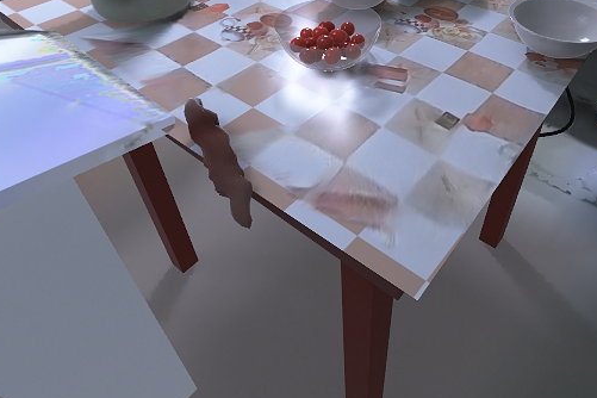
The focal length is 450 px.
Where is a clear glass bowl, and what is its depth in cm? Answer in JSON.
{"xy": [362, 19], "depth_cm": 60.7}
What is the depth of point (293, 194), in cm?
42.2
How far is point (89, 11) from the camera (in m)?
0.714
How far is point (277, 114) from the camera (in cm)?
51.2
